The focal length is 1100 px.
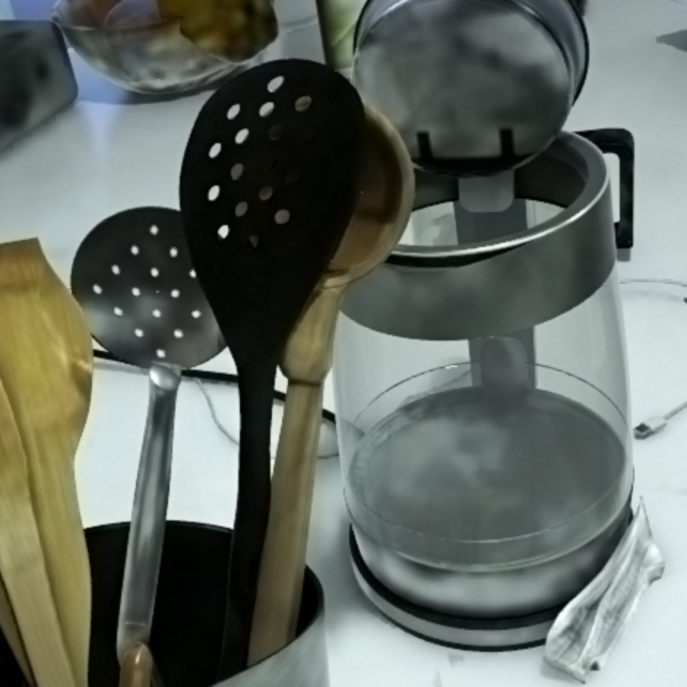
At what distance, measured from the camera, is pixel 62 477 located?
46.8cm

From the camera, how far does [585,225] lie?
49.2cm

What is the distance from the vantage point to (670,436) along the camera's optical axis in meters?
0.72

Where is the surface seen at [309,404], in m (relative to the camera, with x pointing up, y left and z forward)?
(-0.025, 0.015, 0.451)

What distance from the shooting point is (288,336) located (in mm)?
439

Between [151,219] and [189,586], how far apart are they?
170 millimetres

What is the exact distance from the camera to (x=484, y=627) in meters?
0.59

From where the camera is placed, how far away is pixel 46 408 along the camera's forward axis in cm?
46.6

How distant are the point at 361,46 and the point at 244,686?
0.28 m

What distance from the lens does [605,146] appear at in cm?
83.6

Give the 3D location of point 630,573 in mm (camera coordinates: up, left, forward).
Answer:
(-125, -153, 608)

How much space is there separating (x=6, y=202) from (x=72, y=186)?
0.07 meters

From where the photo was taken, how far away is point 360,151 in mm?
412
